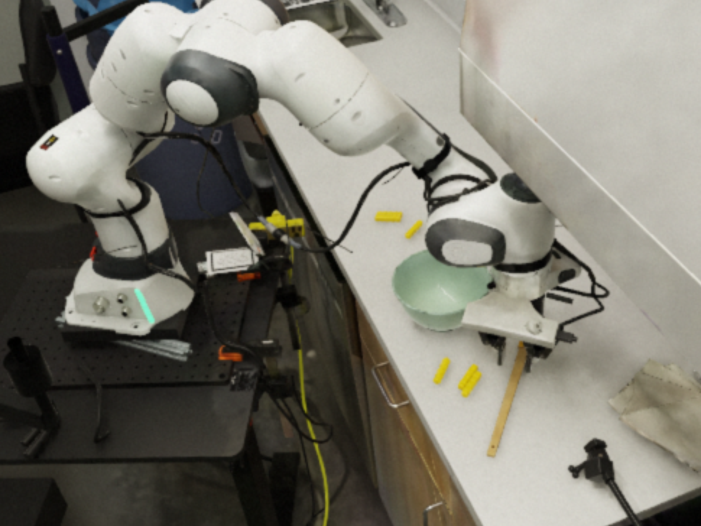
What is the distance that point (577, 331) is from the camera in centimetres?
141.6

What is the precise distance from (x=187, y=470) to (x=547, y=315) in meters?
1.30

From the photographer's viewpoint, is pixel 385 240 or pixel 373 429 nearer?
pixel 385 240

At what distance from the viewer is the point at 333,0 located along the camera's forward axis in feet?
8.27

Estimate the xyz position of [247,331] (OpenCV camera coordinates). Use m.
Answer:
(-0.183, 0.122, 1.523)

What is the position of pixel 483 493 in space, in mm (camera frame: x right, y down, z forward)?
(189, 326, 1201)

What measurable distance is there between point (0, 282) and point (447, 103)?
1062mm

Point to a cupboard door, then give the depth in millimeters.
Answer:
(412, 510), 1745 millimeters

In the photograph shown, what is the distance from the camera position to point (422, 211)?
1.70 meters

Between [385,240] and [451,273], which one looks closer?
[451,273]

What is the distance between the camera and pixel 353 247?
1.64 m

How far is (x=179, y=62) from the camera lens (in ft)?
3.29

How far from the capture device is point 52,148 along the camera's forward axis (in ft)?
3.99

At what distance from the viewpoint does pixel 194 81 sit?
1.00 m

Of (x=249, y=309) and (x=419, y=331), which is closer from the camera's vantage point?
(x=419, y=331)

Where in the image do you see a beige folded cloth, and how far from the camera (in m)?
[697,414], 1.255 m

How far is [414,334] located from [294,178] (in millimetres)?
567

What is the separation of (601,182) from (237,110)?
20.09 inches

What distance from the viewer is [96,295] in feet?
4.79
